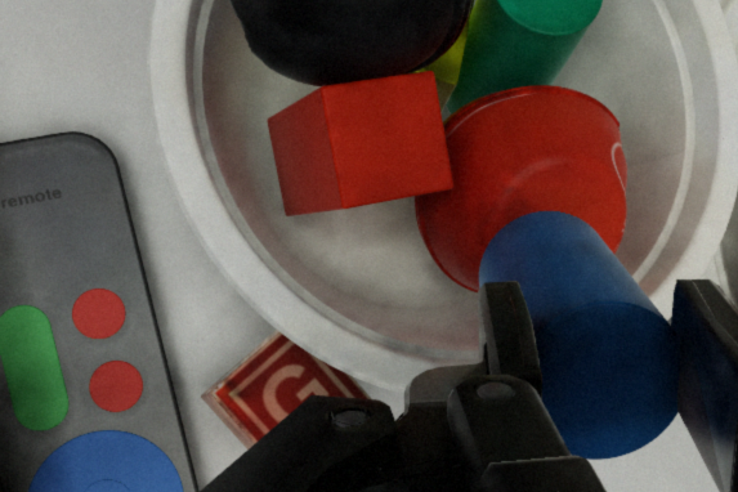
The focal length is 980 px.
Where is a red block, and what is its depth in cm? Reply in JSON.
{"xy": [332, 162], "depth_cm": 22.5}
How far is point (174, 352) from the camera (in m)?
0.269
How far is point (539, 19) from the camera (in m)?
0.243
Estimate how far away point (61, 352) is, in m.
0.252
